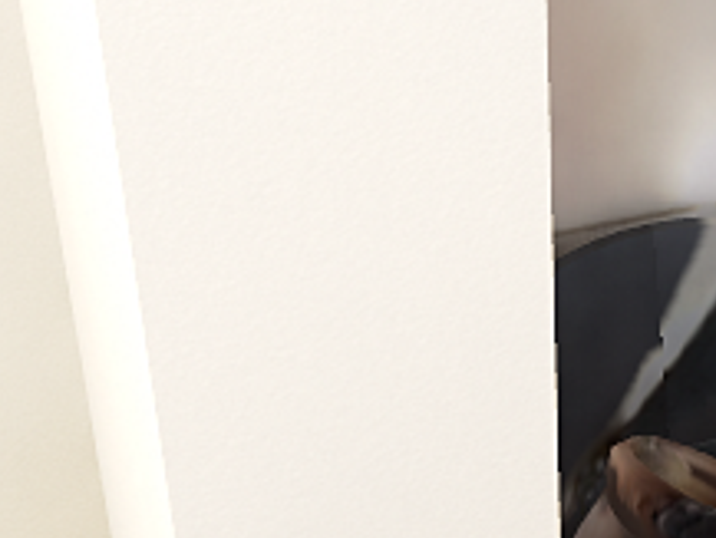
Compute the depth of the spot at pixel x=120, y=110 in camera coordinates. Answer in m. 1.071 meters
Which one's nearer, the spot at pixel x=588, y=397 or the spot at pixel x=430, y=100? The spot at pixel x=430, y=100
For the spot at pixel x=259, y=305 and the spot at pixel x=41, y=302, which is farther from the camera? The spot at pixel x=41, y=302
